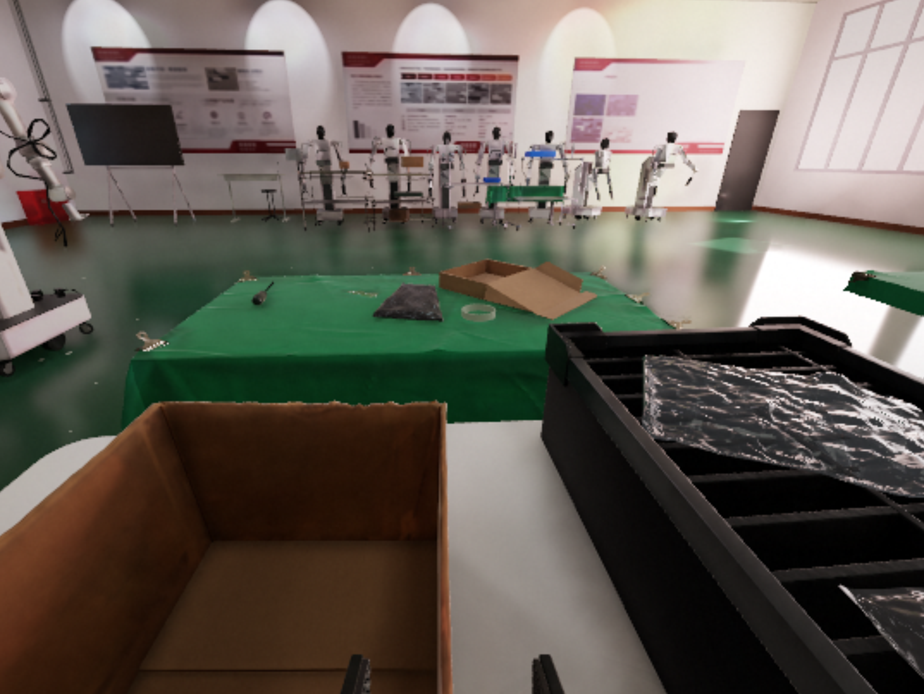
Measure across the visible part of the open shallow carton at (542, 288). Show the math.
True size ≈ 40.7 cm
Edge pixels: (461, 265), (586, 301)
Size in pixels = √((586 - 461)² + (301 - 265)²) = 130 px
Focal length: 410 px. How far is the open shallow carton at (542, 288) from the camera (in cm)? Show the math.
Depth = focal length × true size / size in pixels = 410 × 40.7 / 130 = 128.4 cm
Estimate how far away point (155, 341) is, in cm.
89.0
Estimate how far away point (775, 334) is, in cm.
50.3
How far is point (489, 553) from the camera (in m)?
0.390
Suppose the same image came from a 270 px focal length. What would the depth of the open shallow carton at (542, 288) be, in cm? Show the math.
Depth = focal length × true size / size in pixels = 270 × 40.7 / 130 = 84.5 cm
